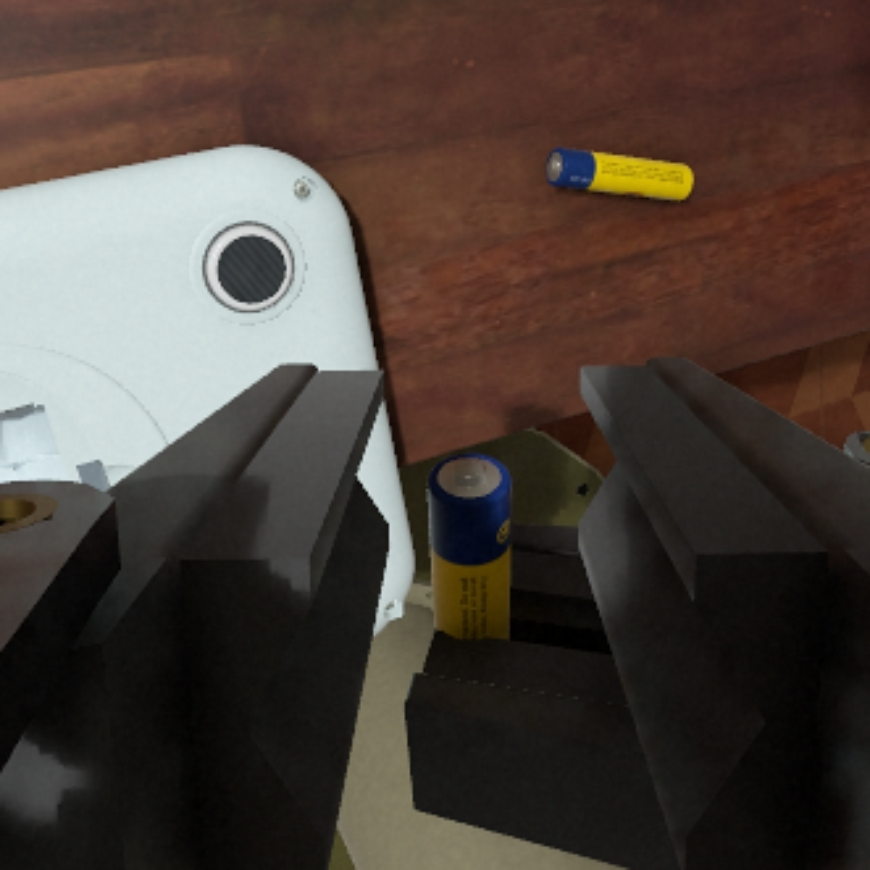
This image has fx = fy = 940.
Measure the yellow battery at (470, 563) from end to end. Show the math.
Real size ≈ 2.5 cm
Endpoints: (470, 452), (470, 638)
Apparent size = 638 - 452 = 186 px
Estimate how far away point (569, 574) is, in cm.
13.2
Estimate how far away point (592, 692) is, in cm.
11.5
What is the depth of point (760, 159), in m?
0.286
